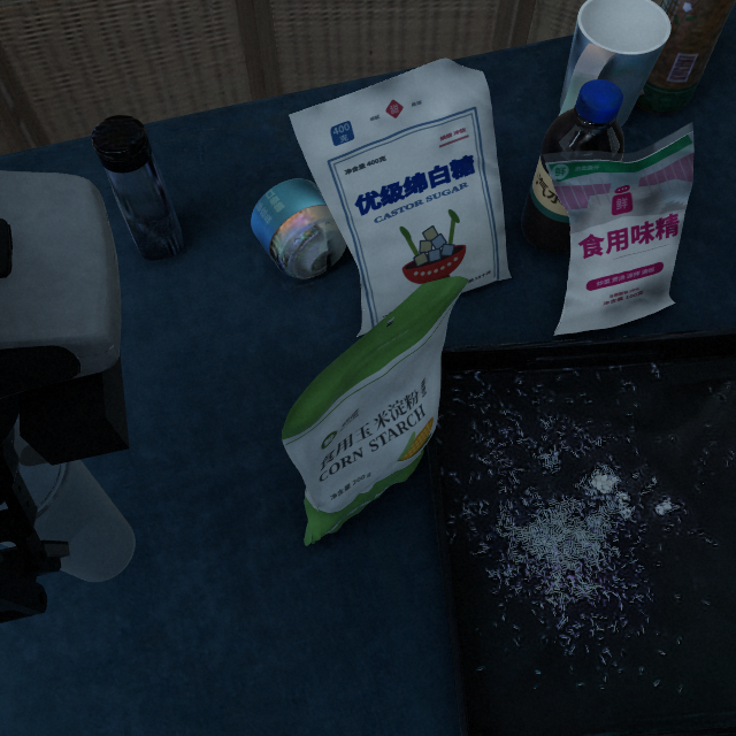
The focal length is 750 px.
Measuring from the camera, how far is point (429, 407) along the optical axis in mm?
478

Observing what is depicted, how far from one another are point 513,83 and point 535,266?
0.22 meters

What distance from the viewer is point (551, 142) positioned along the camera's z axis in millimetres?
552

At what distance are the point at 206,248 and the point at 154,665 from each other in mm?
335

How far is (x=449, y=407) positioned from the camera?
0.57m

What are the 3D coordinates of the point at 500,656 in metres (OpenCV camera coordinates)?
(0.087, 0.188, 0.489)

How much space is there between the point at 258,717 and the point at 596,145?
451 mm

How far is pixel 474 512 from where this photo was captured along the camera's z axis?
53.3 centimetres

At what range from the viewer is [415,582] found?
1.694ft

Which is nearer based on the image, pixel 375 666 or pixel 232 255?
pixel 375 666

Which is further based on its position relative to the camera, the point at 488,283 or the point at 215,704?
the point at 488,283

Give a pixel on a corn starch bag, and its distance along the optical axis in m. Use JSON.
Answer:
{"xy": [374, 408], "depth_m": 0.444}

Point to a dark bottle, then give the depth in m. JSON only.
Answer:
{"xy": [132, 199], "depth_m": 0.569}

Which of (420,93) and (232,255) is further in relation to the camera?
(232,255)

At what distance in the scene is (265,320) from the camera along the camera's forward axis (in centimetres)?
61.3

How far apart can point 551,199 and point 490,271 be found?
73mm

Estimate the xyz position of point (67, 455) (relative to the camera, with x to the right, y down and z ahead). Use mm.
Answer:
(-96, 28, 239)

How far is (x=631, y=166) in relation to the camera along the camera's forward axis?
511mm

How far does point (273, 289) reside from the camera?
627 millimetres
